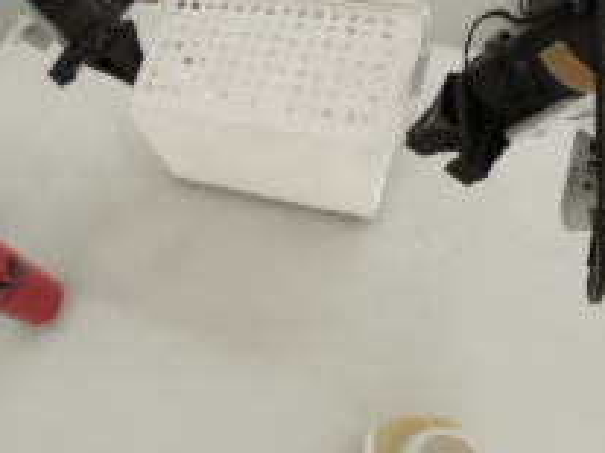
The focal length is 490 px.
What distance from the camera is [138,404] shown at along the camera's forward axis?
18.61 inches

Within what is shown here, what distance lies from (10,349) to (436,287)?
434 mm

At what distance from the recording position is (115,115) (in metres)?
0.61

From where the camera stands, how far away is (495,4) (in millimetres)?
695

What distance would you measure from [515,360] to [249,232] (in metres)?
0.27

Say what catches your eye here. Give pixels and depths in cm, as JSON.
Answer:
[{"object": "white basket", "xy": [328, 156], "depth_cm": 41.5}, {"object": "soda can", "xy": [7, 293], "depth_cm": 41.8}]

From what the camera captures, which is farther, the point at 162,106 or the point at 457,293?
the point at 457,293

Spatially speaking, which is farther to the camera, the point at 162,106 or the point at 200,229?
the point at 200,229

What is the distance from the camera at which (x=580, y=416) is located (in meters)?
0.46

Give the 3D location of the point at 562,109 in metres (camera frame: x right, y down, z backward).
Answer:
(0.156, -0.077, -0.329)

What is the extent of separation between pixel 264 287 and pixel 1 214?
13.37 inches

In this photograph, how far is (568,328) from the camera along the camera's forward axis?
0.49 metres

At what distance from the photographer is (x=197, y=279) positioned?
51.7cm

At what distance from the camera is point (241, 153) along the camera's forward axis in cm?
45.2

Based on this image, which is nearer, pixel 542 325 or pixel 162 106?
pixel 162 106

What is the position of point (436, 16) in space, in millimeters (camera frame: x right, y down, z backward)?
(180, -301, -694)

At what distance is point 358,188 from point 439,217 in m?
0.11

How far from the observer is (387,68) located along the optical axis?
0.41 m
